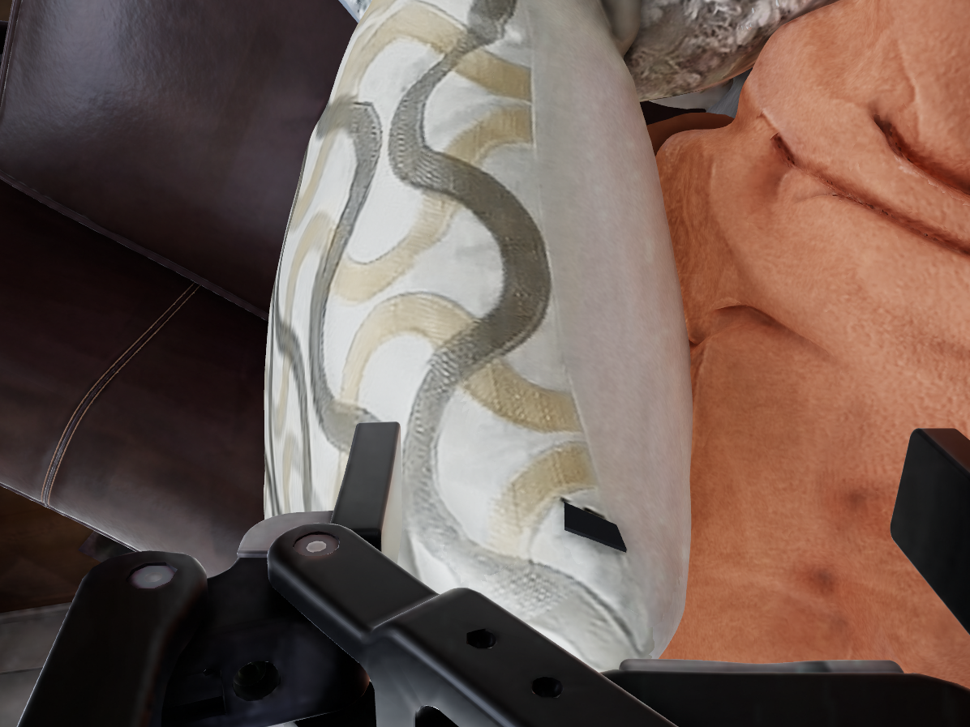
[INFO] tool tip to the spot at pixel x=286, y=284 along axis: 36.3 cm
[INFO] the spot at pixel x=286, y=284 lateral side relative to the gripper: Left
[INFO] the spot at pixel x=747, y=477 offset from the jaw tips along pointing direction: 25.9 cm
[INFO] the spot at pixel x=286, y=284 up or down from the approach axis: Down
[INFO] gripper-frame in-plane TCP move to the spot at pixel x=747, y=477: Right by 11.0 cm and down by 14.6 cm
